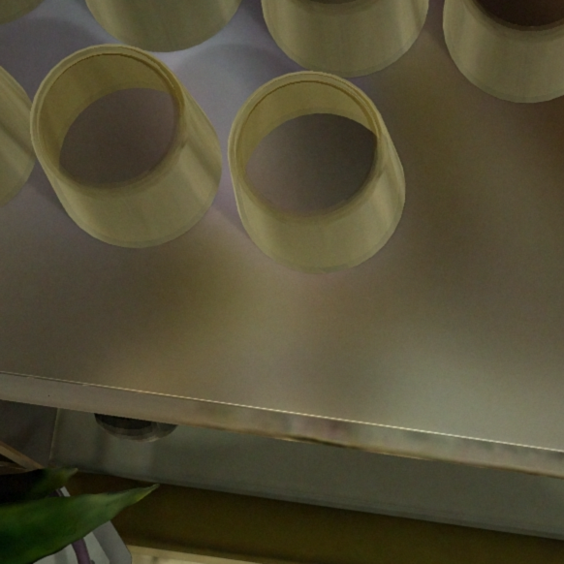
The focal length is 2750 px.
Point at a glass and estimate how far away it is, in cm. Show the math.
Pixel: (342, 150)
Opposite edges: (236, 201), (392, 143)
Size in pixels = sqrt((392 - 236)^2 + (201 - 143)^2) = 166 px
True size: about 6.3 cm
Distance from the camera = focal length * true size / size in pixels = 2750 * 6.3 / 166 = 104.4 cm
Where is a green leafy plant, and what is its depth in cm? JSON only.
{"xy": [45, 530], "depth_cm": 114.7}
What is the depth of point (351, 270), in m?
1.06
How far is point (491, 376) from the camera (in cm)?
105.6
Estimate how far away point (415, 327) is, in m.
1.06
